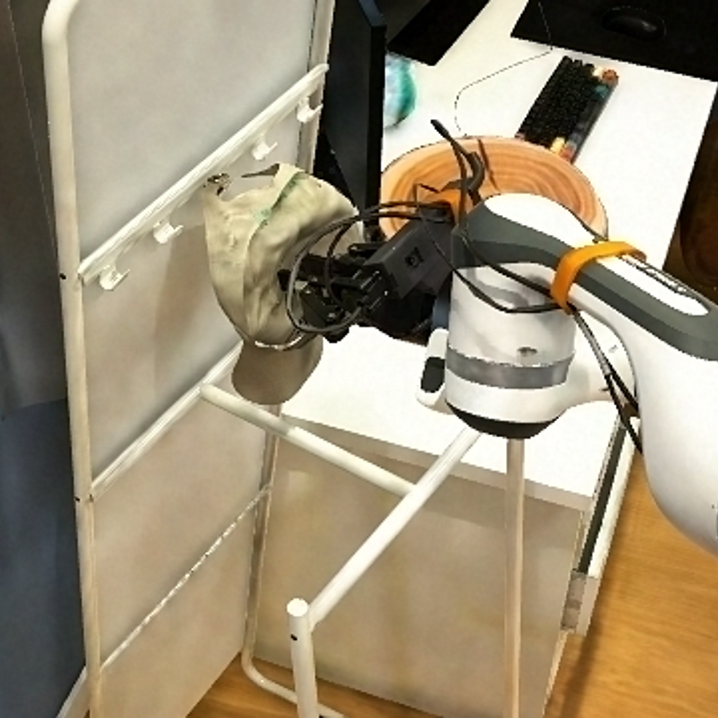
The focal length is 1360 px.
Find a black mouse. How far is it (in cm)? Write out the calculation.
Location: (629, 16)
Opposite edges: (602, 14), (666, 32)
Span in pixels = √((666 − 602)² + (32 − 14)²) = 66 px
Real span ≈ 11.5 cm
Distance = focal length × real span / span in pixels = 1360 × 11.5 / 66 = 237.0 cm
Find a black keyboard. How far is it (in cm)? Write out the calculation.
Location: (559, 116)
Opposite edges: (540, 91), (596, 121)
Span in pixels = √((596 − 540)² + (121 − 91)²) = 64 px
Real span ≈ 10.4 cm
Distance = focal length × real span / span in pixels = 1360 × 10.4 / 64 = 221.0 cm
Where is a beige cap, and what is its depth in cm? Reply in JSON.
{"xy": [304, 202], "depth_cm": 126.5}
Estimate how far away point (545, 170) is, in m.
2.06
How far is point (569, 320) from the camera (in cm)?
100.1
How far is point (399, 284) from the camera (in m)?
1.08
